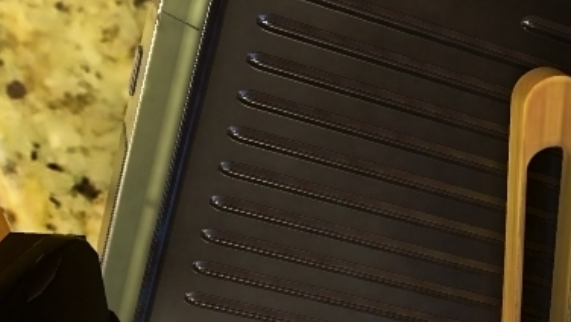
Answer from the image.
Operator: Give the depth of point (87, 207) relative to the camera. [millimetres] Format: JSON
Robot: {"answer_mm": 393}
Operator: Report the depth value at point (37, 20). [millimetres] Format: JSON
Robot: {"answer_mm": 368}
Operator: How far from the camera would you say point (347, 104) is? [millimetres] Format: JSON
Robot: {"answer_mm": 279}
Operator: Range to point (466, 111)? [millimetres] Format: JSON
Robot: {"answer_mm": 278}
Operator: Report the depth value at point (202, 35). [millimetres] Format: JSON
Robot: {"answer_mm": 268}
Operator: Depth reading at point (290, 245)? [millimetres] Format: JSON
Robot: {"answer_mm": 296}
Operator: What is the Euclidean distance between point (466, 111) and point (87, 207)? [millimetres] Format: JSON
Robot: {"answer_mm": 208}
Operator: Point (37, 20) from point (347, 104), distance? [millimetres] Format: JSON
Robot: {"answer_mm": 168}
